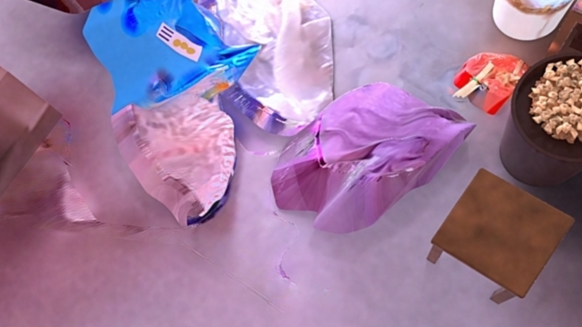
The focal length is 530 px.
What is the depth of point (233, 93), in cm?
215.1
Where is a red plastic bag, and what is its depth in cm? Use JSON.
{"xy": [503, 85], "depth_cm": 192.3}
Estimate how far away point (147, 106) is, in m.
2.093
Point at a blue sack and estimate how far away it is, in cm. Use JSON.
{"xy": [159, 24], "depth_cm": 202.0}
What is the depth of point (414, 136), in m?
1.785
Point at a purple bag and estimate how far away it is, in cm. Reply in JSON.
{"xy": [373, 166], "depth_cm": 179.6}
